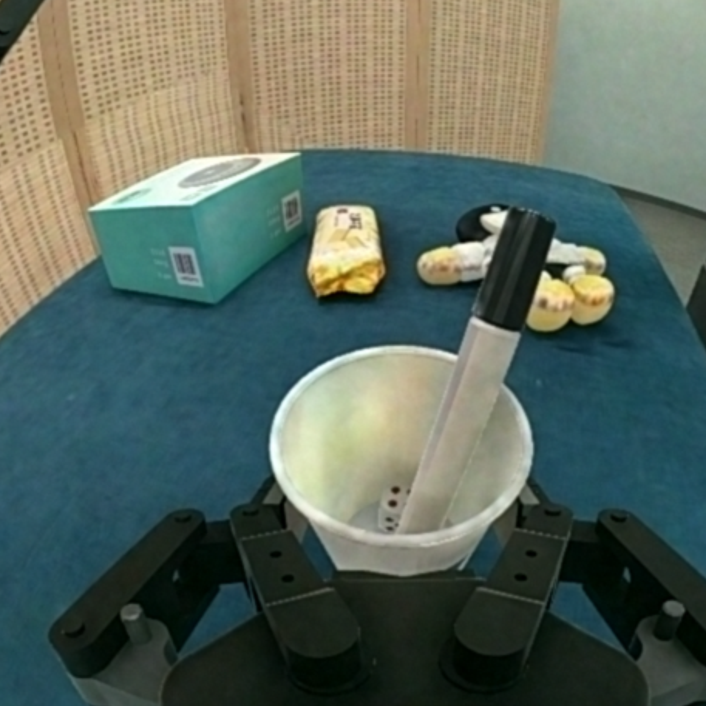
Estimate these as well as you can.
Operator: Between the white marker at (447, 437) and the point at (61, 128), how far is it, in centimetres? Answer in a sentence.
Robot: That's roughly 93.4 centimeters.
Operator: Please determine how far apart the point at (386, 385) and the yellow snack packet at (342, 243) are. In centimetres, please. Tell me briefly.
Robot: approx 24.5 centimeters
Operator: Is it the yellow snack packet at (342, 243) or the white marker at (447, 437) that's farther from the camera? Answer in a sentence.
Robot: The yellow snack packet is the farther one.
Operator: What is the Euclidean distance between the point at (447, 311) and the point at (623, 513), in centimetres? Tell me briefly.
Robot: About 25.2 centimeters, straight-line.
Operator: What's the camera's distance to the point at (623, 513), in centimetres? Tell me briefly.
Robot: About 9.1 centimeters from the camera.
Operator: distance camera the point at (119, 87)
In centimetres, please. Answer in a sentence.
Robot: The camera is 71.6 centimeters from the point at (119, 87).
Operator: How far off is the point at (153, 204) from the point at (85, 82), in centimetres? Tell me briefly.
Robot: About 66.0 centimeters, straight-line.
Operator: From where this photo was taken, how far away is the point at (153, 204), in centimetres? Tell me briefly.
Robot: About 32.9 centimeters from the camera.
